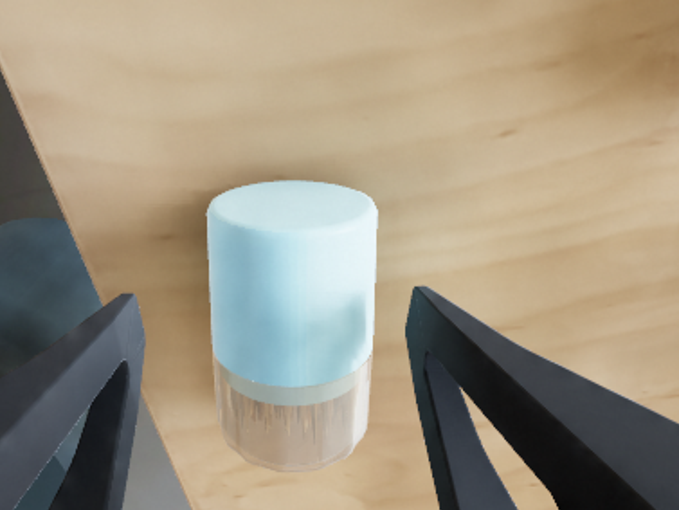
Operator: Let me know the depth of pixel (269, 193). I need it in mm.
Robot: about 129 mm
Operator: Given pixel (478, 480) and pixel (47, 285), return the one farther from the camera.
Robot: pixel (47, 285)
Operator: Quick check: how far is pixel (218, 267) from the clear container at pixel (283, 236), in mm?
Robot: about 20 mm
Operator: Give me the range from the camera to the clear container at pixel (283, 236). I need it in mm.
Robot: about 107 mm
Operator: Between pixel (13, 384) and pixel (47, 285), what's the distance, in mm?
Robot: about 386 mm
Operator: Which one is closer to the lens, pixel (13, 384) or pixel (218, 267), in this image?
Robot: pixel (13, 384)
Operator: Range to pixel (562, 375), in mm?
Robot: about 75 mm
